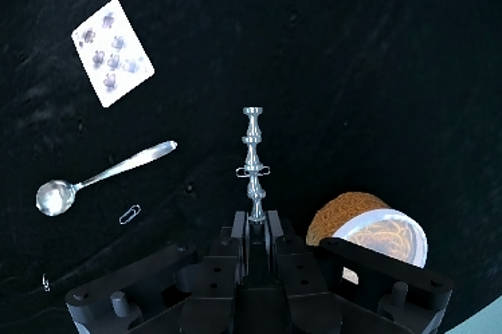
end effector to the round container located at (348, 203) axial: 4.8 centimetres
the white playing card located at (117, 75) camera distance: 20.7 centimetres
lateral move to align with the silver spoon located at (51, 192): Left: 20.0 centimetres
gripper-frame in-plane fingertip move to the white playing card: Left: 11.7 centimetres and up: 10.0 centimetres
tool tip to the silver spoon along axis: 6.4 centimetres
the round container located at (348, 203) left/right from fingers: Right: 7.1 centimetres
